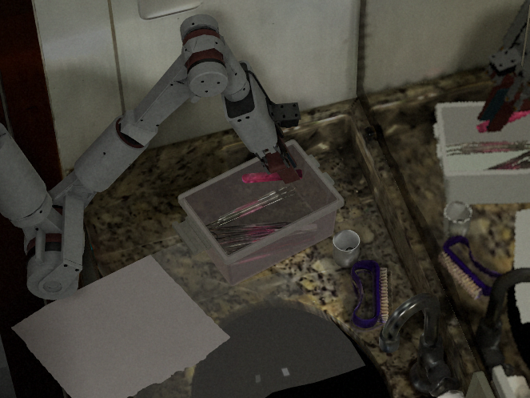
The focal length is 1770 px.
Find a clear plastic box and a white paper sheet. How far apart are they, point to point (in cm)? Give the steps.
Clear plastic box: pixel (323, 209), depth ≈ 240.3 cm
White paper sheet: pixel (119, 355), depth ≈ 237.2 cm
Difference in the image plane ≈ 33.9 cm
Depth difference = 240.3 - 237.2 = 3.1 cm
Distance = √(difference in the image plane² + depth difference²) = √(33.9² + 3.1²) = 34.0 cm
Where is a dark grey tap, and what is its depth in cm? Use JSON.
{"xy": [431, 369], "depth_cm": 227.5}
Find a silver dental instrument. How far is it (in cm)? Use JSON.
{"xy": [226, 219], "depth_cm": 249.1}
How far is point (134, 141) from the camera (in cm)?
218.1
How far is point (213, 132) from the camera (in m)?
2.49
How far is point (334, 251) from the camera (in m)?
2.43
